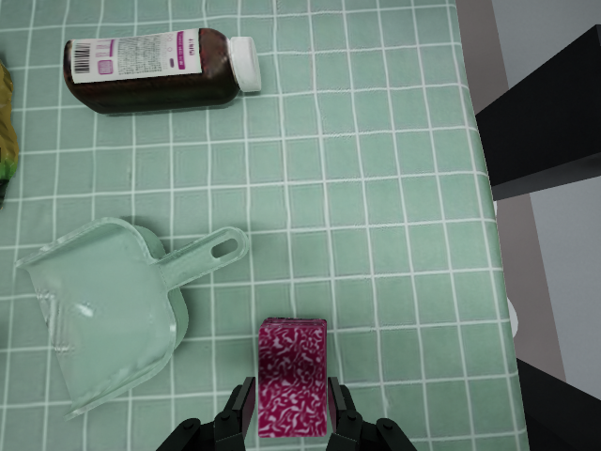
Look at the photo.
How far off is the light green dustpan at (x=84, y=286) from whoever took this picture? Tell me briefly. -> Estimated at 8.1 inches.
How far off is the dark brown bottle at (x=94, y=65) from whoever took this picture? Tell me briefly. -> Estimated at 7.3 inches.
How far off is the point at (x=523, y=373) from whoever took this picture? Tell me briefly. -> Estimated at 17.2 inches.
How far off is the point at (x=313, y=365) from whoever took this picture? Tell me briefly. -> Estimated at 7.3 inches.
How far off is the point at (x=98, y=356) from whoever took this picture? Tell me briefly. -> Estimated at 7.8 inches.
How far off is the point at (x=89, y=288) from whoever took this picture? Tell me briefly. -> Estimated at 8.0 inches.
